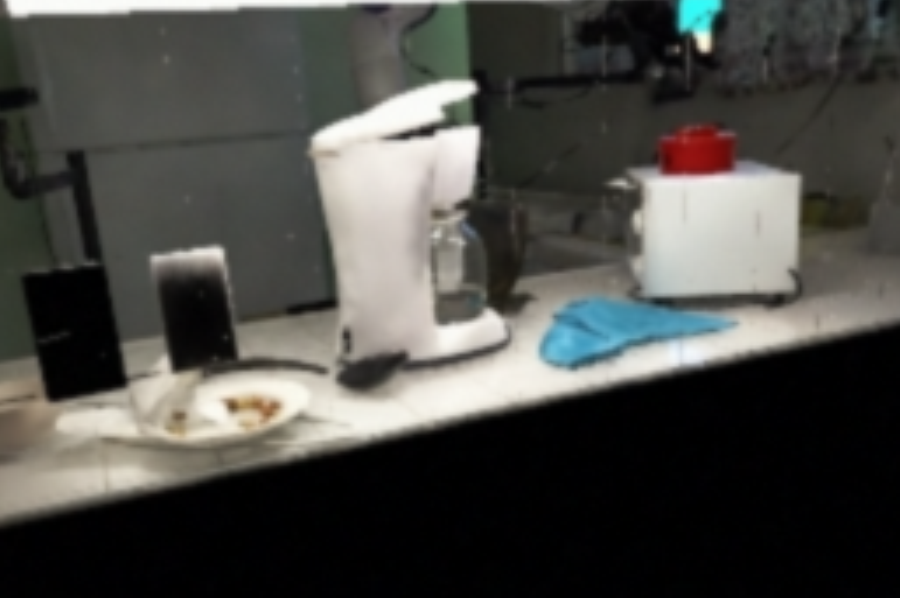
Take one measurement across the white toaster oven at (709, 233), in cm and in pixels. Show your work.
Physical size ≈ 27.4 cm
Edges: (627, 236), (798, 231)
Apparent size = √((798 - 627)² + (236 - 231)²) = 171 px
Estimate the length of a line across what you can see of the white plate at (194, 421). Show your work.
Physical size ≈ 18.8 cm
Edges: (136, 429), (307, 395)
Apparent size = √((307 - 136)² + (429 - 395)²) = 174 px
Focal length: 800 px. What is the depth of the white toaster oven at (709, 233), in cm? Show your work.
Depth = focal length × physical size / apparent size = 800 × 27.4 / 171 = 128.2 cm
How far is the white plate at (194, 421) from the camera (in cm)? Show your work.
Depth = focal length × physical size / apparent size = 800 × 18.8 / 174 = 86.4 cm
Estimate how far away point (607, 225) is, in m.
2.500
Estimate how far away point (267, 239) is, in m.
2.670
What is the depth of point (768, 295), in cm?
124.3
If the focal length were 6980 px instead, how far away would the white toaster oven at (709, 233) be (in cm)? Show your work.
Depth = focal length × physical size / apparent size = 6980 × 27.4 / 171 = 1118.4 cm
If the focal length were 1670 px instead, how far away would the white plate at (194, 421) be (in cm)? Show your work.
Depth = focal length × physical size / apparent size = 1670 × 18.8 / 174 = 180.4 cm
